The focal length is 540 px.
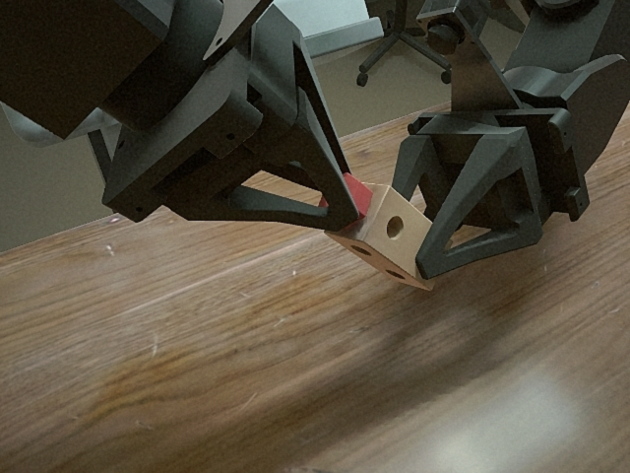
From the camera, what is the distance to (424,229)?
0.902 feet

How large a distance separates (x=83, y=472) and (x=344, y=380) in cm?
15.8

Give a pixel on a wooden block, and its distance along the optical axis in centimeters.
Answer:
[375,235], 25.4 centimeters

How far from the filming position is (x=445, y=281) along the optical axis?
39.8 centimetres

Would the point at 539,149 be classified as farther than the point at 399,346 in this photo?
No

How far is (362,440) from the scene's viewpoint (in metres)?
0.313

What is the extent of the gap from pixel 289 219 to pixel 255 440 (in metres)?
0.149

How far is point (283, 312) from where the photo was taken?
14.97 inches

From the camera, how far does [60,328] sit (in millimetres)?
375

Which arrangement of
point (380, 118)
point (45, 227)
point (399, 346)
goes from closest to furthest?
point (399, 346), point (45, 227), point (380, 118)

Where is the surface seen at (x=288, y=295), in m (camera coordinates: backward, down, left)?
(-0.391, 0.042, 0.019)

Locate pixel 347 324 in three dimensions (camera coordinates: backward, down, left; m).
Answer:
(-0.372, 0.060, -0.023)

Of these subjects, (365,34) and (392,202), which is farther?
(365,34)

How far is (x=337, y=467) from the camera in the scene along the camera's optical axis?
303mm

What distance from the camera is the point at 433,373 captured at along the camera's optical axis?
1.126ft

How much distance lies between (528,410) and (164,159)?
0.875ft

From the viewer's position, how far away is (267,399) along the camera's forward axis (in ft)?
1.093

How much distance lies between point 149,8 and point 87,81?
0.098 ft
